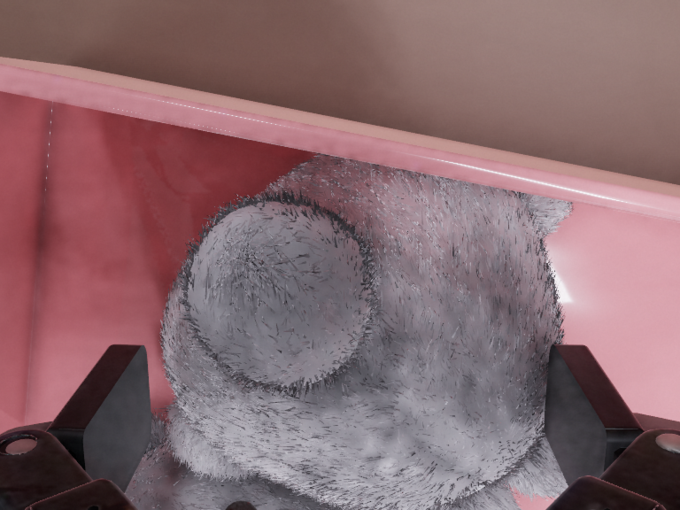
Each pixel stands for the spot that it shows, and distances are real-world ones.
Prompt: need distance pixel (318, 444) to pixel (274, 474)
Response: Approximately 3.1cm.

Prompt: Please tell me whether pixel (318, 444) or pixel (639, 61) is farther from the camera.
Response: Looks like pixel (639, 61).

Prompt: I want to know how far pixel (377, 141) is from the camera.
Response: 10.6cm from the camera.

